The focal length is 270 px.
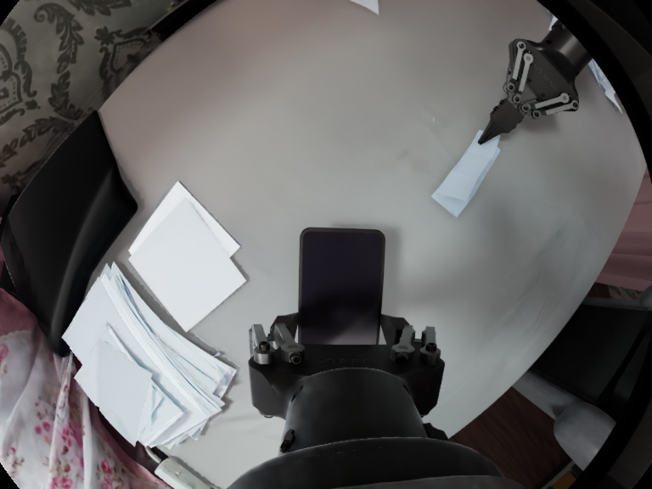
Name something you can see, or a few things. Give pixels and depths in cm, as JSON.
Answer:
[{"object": "white paper", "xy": [459, 182], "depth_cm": 24.0}, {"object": "black phone", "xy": [330, 255], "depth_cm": 21.6}]

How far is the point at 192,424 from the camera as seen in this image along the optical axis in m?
0.25

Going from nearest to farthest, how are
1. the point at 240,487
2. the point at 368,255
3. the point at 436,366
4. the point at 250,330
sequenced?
the point at 240,487 < the point at 436,366 < the point at 250,330 < the point at 368,255

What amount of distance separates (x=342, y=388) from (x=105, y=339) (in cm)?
33.0

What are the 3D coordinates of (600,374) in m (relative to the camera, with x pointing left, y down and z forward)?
(-0.354, 0.168, 0.188)

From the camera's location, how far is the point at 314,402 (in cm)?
7.1

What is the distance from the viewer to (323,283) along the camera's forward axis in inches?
8.53

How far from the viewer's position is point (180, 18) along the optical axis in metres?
0.30

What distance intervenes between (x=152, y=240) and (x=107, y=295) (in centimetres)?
9.9

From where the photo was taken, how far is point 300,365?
0.11 meters

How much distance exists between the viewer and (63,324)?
0.25m

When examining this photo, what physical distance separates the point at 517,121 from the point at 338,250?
22.5 cm

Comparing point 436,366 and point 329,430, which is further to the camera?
point 436,366

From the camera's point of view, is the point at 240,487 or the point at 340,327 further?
the point at 340,327

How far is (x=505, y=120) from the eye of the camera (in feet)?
0.69

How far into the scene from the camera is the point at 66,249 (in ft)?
0.84

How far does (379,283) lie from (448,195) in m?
0.11

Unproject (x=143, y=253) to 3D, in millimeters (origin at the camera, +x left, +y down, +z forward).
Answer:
(210, 10, 263)
